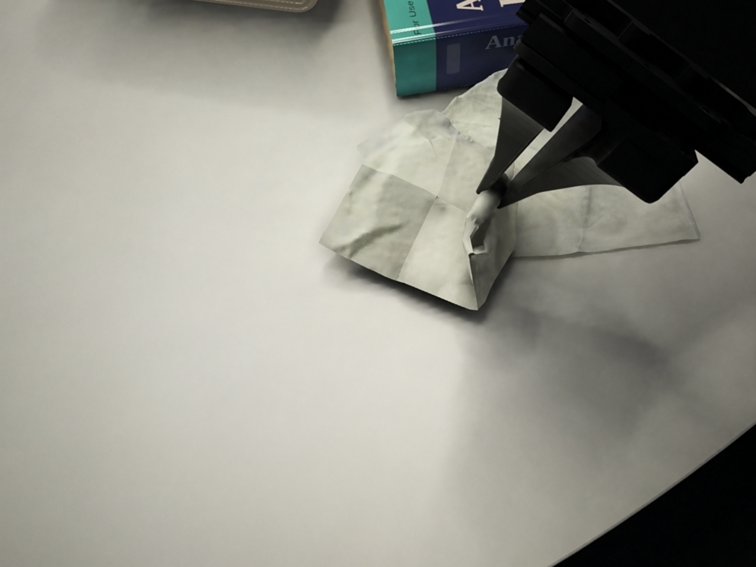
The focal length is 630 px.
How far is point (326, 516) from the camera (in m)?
0.29
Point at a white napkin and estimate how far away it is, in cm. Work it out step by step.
Location: (460, 244)
Edge pixels: (357, 171), (516, 234)
Apparent span = √((516 − 357)² + (234 − 171)²) = 171 px
Physical span ≈ 8.9 cm
Depth = focal length × physical span / apparent span = 630 × 8.9 / 171 = 32.8 cm
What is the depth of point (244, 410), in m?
0.32
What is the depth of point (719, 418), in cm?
29.7
